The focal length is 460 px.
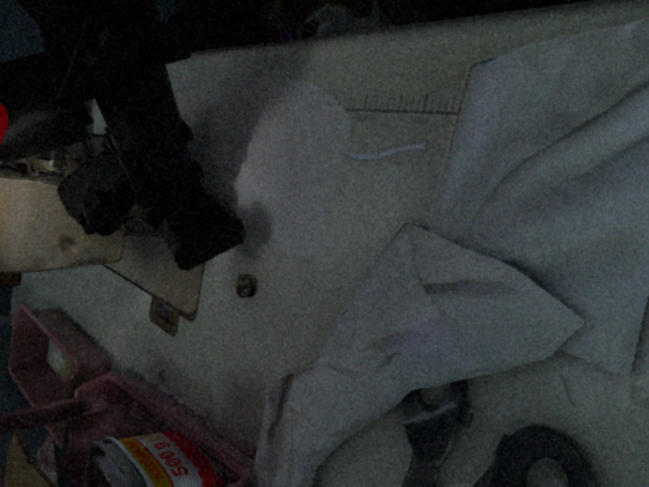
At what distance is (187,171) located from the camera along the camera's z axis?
0.385m

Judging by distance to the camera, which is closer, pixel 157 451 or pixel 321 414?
pixel 321 414

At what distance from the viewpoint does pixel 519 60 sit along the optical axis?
0.272 m

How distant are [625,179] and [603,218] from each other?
0.020 metres

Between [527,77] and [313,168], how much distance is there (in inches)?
6.52

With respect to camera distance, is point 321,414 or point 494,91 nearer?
point 494,91

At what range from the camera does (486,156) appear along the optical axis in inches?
10.95

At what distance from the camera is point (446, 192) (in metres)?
0.296

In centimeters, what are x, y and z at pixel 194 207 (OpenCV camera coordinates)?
(-10.8, -3.0, 36.9)

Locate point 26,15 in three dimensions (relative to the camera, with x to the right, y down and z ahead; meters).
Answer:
(-1.029, -0.787, 1.505)

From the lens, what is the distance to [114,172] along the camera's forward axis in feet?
1.166

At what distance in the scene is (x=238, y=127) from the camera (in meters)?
0.435

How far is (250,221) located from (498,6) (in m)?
0.276

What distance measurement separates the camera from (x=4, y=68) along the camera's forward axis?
281 millimetres

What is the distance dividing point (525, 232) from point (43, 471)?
1.047 feet

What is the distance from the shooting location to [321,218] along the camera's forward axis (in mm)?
366

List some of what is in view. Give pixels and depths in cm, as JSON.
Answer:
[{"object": "white cloth", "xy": [437, 300], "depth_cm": 28.0}, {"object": "scissors", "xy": [429, 456], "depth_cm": 29.3}]

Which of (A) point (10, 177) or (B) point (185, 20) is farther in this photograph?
(B) point (185, 20)
